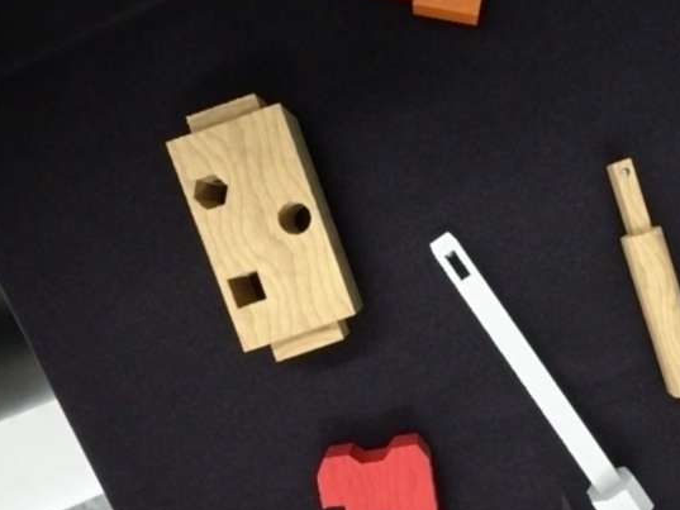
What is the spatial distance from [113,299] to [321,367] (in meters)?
0.12

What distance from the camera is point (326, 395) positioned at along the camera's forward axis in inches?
11.23

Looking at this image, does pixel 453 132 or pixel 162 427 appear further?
pixel 162 427

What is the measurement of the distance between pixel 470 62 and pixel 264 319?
0.17 meters

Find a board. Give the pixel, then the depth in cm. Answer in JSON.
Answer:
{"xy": [258, 179], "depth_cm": 25.7}

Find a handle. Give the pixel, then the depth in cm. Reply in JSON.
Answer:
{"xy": [676, 375], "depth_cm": 23.2}

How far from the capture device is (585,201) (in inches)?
10.03

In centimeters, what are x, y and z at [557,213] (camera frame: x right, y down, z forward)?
(12.0, -2.3, 25.8)

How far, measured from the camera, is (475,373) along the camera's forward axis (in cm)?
26.9

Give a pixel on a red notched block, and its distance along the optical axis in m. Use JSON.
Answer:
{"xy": [381, 484], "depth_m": 0.264}

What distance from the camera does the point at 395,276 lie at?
0.905 feet

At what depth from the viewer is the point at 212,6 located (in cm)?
29.1

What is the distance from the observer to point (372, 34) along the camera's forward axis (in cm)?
27.5

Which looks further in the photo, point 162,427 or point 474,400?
point 162,427

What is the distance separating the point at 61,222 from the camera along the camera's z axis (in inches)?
12.20

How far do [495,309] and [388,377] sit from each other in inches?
2.82

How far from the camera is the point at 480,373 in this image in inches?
10.56

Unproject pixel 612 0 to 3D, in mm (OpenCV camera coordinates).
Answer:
(146, -136, 250)

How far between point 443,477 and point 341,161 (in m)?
0.19

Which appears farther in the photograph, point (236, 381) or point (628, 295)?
point (236, 381)
